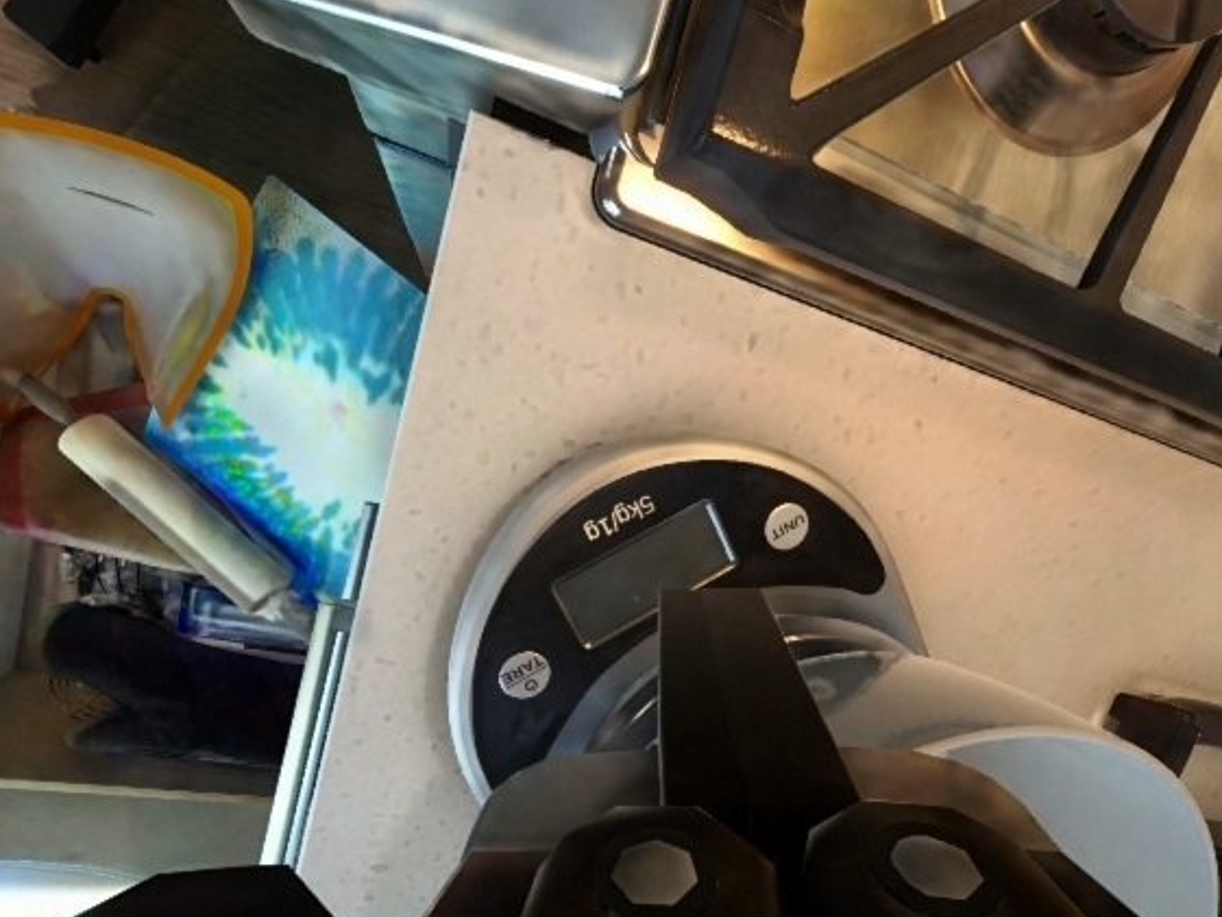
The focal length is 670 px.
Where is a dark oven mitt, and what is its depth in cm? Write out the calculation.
Pixel: (151, 685)
Edge pixels: (143, 751), (170, 631)
Size in pixels = √((170 - 143)² + (751 - 631)²) = 123 px
Actual size ≈ 14.7 cm
Depth = focal length · actual size / size in pixels = 670 · 14.7 / 123 = 80.1 cm
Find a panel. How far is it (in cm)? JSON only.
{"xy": [425, 201], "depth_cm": 34.8}
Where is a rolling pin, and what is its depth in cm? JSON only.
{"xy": [223, 545], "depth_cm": 71.7}
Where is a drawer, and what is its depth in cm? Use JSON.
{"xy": [312, 689], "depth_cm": 27.2}
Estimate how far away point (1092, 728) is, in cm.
14.3
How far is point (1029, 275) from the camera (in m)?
0.183
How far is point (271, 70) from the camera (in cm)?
88.0
